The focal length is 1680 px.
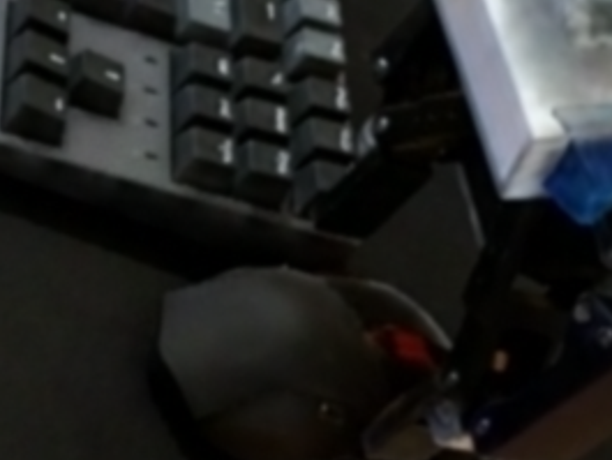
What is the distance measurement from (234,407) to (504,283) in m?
0.10

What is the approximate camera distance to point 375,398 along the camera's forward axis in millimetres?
508

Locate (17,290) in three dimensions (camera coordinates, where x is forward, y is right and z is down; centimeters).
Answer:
(49.7, -8.6, 1.8)

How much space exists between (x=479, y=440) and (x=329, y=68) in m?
0.19

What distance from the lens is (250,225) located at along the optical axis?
21.26 inches

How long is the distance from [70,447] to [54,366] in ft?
0.09

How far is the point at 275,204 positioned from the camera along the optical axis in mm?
542

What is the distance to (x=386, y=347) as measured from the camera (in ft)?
1.71

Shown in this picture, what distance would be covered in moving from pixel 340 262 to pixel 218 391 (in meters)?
0.09

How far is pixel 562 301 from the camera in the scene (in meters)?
0.46

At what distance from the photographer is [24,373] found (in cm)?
48.0

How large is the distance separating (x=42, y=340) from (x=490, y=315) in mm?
135

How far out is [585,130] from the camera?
1.024ft

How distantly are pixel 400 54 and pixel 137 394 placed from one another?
12.7cm

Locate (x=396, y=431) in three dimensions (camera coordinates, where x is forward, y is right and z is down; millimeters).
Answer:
(470, 25, 56)

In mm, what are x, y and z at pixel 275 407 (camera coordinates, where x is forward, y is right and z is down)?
(490, -9, 52)

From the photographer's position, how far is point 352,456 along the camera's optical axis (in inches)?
20.19

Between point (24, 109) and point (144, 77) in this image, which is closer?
point (24, 109)

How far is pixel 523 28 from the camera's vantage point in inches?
12.75
